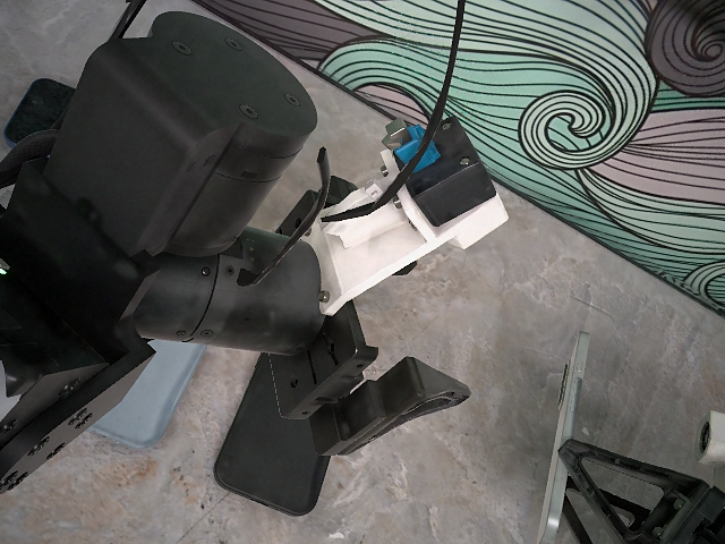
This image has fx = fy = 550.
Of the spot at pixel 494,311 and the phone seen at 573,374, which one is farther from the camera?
the spot at pixel 494,311
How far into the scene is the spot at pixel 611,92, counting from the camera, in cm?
57.4 centimeters
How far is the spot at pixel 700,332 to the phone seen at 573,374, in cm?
40.2 centimeters
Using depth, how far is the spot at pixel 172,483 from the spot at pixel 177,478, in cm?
0.4 centimeters
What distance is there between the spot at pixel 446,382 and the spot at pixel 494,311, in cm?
28.4 centimeters
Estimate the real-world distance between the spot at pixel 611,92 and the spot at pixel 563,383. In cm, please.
32.1 centimeters
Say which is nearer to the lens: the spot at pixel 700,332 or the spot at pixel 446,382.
the spot at pixel 446,382
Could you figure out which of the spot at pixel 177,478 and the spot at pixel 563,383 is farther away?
the spot at pixel 563,383
